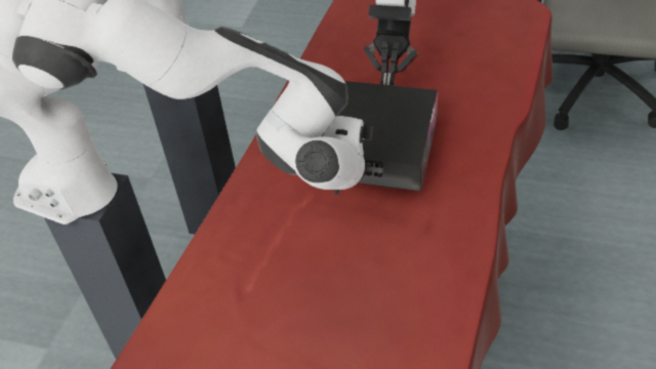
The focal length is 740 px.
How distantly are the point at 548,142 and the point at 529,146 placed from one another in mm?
985

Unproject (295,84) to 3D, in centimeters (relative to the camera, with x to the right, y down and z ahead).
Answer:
(-5.3, -16.5, 122.2)

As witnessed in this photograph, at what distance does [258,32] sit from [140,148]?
85.7 cm

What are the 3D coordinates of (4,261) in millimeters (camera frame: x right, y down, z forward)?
(-1094, 262, 2510)

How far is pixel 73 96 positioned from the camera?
10.298 feet

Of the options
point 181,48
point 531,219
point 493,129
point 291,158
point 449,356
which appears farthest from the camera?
point 531,219

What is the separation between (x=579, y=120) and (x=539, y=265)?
742 millimetres

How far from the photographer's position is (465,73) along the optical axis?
183.2 cm

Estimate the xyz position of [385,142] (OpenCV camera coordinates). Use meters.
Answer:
(0.120, -0.086, 1.542)

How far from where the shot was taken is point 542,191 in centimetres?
256.4

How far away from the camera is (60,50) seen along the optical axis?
1.048 metres

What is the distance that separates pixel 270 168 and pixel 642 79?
1.941 m

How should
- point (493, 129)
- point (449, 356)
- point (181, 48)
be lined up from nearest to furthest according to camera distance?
1. point (181, 48)
2. point (449, 356)
3. point (493, 129)

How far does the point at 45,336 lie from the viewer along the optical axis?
228.1 cm

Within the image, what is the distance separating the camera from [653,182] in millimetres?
2554

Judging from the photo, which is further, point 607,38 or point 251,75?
point 251,75

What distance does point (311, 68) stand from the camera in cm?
120.9

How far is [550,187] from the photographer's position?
2.575m

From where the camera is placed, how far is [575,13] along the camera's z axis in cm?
264.6

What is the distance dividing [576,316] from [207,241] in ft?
4.046

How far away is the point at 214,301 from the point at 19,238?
1466mm

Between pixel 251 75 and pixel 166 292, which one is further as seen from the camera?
pixel 251 75

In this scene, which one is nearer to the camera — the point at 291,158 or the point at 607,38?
the point at 291,158
